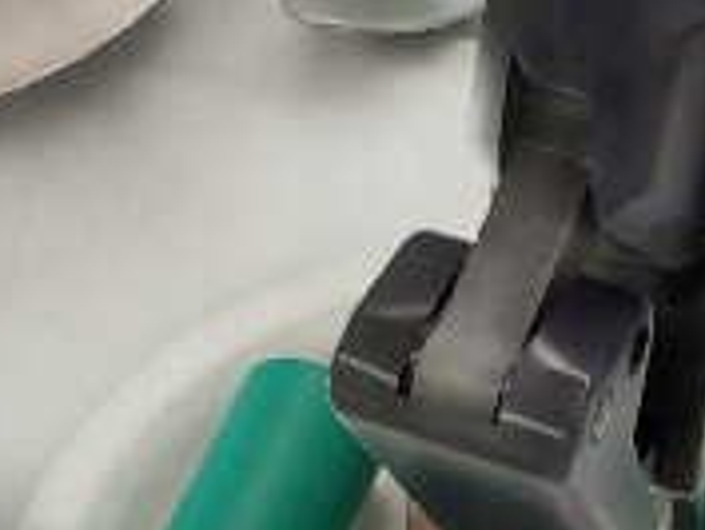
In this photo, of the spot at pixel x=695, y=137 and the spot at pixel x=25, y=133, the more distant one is the spot at pixel x=25, y=133.
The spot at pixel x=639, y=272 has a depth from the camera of 9.2 inches.
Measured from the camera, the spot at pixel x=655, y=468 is 9.6 inches away.
